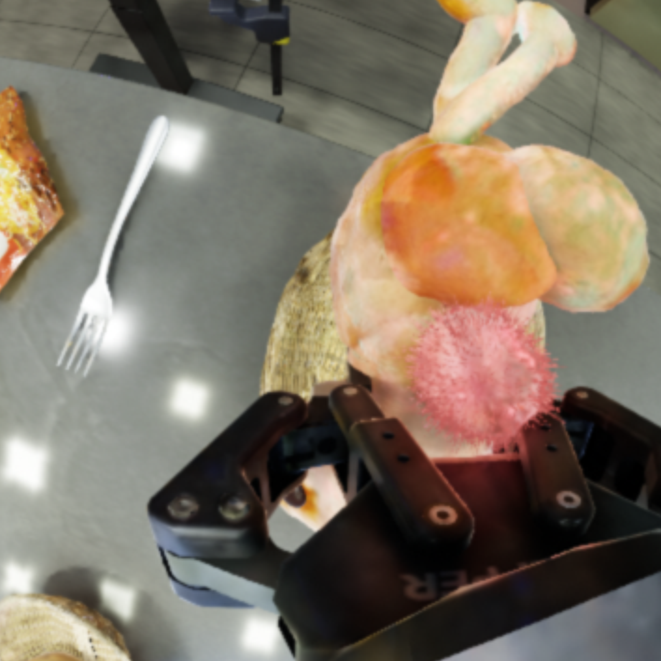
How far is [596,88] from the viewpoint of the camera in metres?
1.258

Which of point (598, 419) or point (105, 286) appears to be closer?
point (598, 419)

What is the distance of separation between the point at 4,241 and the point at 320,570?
0.326 meters

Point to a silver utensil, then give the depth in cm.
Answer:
(96, 299), 28.4 cm

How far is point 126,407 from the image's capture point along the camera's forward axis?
0.295 m

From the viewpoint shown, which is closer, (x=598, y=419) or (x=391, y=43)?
(x=598, y=419)

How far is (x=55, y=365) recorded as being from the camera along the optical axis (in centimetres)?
28.7

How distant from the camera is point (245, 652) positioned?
32.1 centimetres

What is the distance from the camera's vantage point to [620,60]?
126.2 cm

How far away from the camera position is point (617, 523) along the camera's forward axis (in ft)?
0.221

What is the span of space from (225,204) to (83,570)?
342mm

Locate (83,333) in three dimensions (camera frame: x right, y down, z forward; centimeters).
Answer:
(-18.3, 0.5, 28.0)

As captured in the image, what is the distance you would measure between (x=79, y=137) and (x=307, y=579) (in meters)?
0.346

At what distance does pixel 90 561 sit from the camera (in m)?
0.300

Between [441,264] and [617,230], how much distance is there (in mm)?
52

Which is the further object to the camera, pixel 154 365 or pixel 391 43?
pixel 391 43

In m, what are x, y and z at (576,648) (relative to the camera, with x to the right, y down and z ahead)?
(0.020, 0.028, 0.025)

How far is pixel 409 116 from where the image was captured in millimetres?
1199
